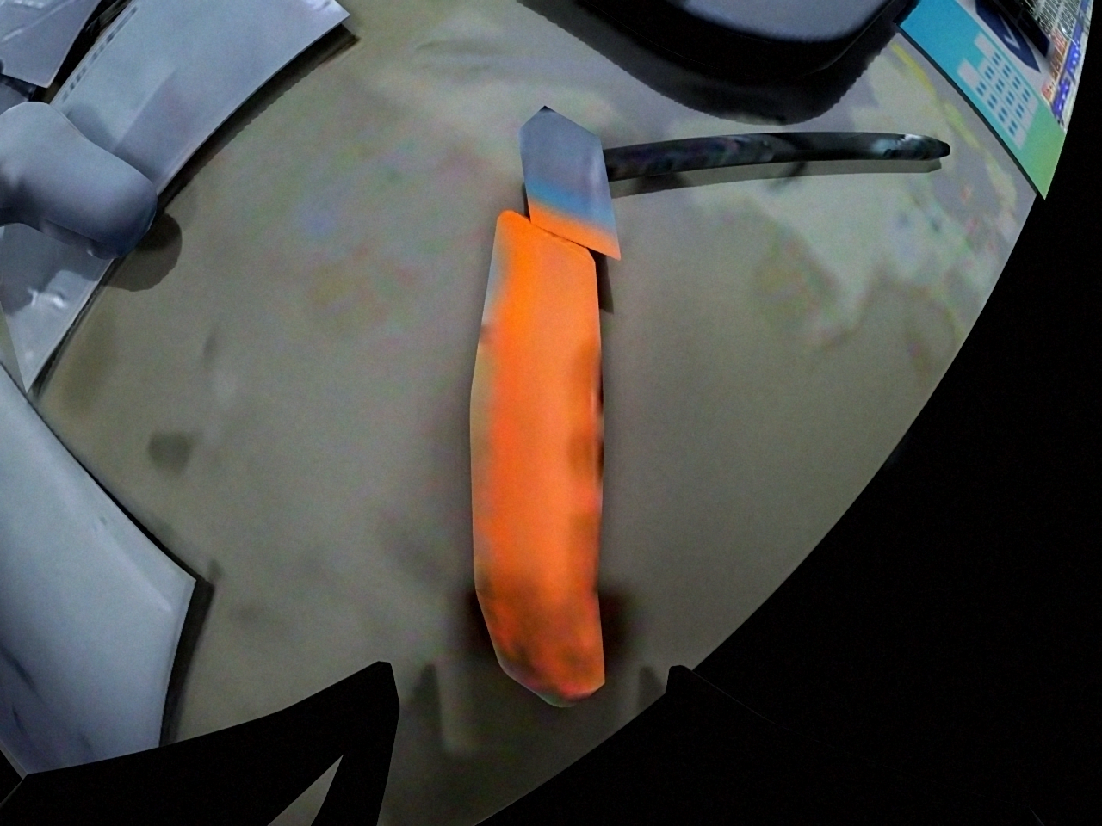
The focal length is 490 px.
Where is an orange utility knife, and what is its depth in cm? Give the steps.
Position in the image: (549, 410)
Edges: (470, 403), (603, 408)
Size in pixels = √((603 − 470)² + (408 − 403)²) = 133 px
True size ≈ 3.1 cm
Depth = focal length × true size / size in pixels = 490 × 3.1 / 133 = 11.4 cm
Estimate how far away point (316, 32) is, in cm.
11.1
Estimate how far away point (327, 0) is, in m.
0.110
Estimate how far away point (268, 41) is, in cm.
10.8
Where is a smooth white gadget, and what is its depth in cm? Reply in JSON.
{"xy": [90, 187], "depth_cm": 9.6}
